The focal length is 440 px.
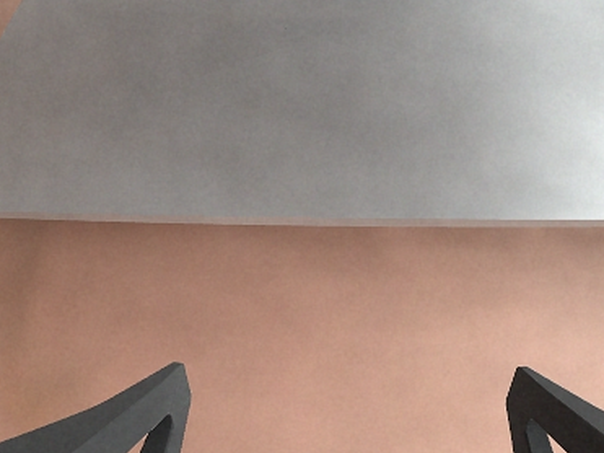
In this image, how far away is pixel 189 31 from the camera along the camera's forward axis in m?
0.785

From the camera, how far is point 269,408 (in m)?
0.748

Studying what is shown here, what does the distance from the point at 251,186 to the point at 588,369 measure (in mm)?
728

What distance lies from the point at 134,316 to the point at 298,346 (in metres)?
0.336

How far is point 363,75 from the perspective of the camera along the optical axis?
0.710 metres

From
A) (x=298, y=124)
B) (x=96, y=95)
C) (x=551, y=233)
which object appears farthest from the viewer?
(x=551, y=233)

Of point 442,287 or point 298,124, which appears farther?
point 442,287

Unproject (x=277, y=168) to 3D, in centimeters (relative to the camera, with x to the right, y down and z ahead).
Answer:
(-3.8, -8.8, 66.2)

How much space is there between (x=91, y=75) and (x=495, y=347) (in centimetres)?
94.5

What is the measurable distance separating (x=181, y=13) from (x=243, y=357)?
69.1 cm

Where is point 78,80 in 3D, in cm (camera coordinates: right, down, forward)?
(-45.6, -28.5, 77.3)

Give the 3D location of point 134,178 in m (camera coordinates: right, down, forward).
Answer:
(-0.276, -0.076, 0.680)

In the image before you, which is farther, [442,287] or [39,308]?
[39,308]

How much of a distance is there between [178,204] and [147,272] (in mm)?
269

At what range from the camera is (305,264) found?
83.5 centimetres

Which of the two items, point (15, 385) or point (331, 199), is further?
point (15, 385)

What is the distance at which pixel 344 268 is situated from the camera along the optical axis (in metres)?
0.826

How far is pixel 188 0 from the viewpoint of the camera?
32.32 inches

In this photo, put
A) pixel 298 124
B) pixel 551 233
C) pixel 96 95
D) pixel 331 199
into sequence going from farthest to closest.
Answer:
pixel 551 233 → pixel 96 95 → pixel 298 124 → pixel 331 199

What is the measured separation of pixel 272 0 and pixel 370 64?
0.260m

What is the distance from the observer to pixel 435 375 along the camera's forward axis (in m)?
0.740

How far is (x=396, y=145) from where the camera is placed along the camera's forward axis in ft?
2.160

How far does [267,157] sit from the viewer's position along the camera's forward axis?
670 millimetres
